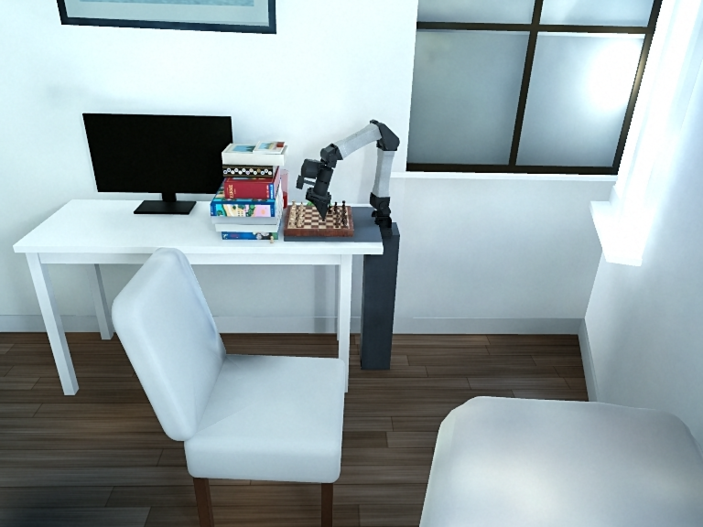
Which is at less depth: the puzzle box near column 238, row 207 or the grey desk mat near column 361, row 214?
Options: the puzzle box | the grey desk mat
the puzzle box

So is the black game box near column 265, row 172 further from the camera than 1.3 m, would you say?
Options: No | Yes
Yes

Measure the fashion book near column 240, row 228 to pixel column 583, row 26, straight line.
Options: 1.66 m | 4.68 m | 2.34 m | 3.31 m
1.66 m

Please tell me the depth of the fashion book near column 240, row 228 as seen from the camera.
Options: 2.07 m | 4.35 m | 0.98 m
2.07 m

camera to pixel column 452, row 13 distance pls
Options: 3.24 m | 2.19 m
2.19 m

